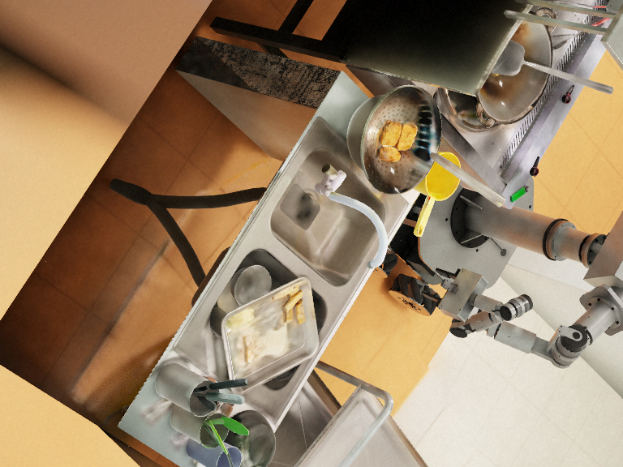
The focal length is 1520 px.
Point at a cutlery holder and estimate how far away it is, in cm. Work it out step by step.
Location: (176, 388)
Edge pixels: (178, 405), (195, 372)
Apparent span = √((195 - 178)² + (405 - 372)²) = 37 px
Actual span ≈ 9.7 cm
Distance = focal length · actual span / apparent span = 1520 · 9.7 / 37 = 398.5 cm
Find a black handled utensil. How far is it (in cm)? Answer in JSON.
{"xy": [235, 384], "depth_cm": 397.7}
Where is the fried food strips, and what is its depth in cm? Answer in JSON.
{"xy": [299, 295], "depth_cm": 438.9}
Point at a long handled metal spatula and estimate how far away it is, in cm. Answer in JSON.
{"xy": [511, 52], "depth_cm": 452.8}
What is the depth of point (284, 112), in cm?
449.0
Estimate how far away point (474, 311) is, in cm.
460.9
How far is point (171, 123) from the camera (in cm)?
481.7
